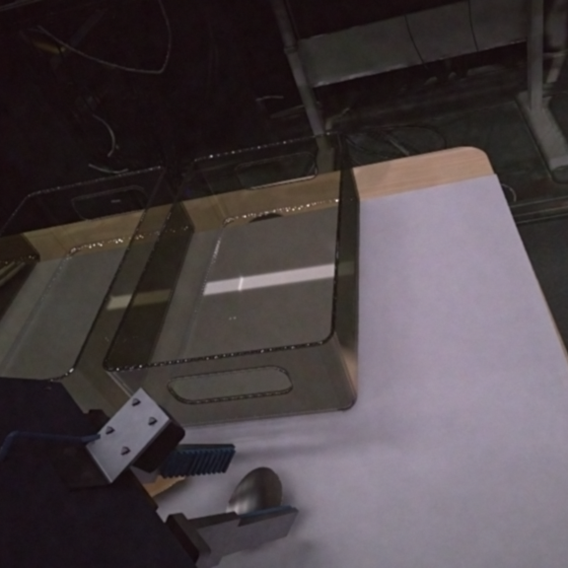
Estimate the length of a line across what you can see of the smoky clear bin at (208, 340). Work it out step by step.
Actual size ~ 16.8 cm
Edges: (139, 279), (358, 279)
Apparent size = 358 - 139 = 219 px
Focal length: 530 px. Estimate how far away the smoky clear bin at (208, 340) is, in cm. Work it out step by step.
Distance = focal length * actual size / apparent size = 530 * 16.8 / 219 = 40.7 cm
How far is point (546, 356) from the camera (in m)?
0.36
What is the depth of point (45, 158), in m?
1.44
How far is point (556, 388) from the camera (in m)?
0.34
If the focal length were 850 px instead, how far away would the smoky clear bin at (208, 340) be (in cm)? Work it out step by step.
Distance = focal length * actual size / apparent size = 850 * 16.8 / 219 = 65.2 cm
